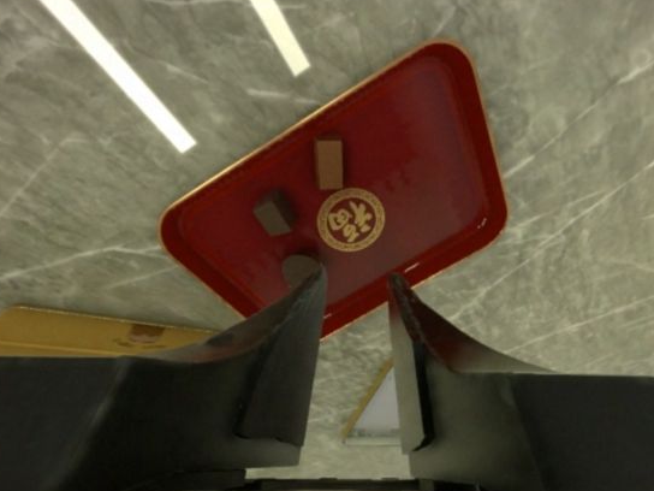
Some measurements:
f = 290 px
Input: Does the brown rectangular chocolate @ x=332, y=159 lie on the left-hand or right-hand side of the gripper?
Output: Left.
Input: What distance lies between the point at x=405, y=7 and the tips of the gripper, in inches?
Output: ~6.5 inches.
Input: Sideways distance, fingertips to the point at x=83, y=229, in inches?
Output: Left by 7.5 inches.
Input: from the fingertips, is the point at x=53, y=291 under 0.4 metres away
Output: Yes.
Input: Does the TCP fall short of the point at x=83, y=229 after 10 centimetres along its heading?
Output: No.
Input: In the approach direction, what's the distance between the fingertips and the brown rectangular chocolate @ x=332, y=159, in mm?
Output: ~94 millimetres.
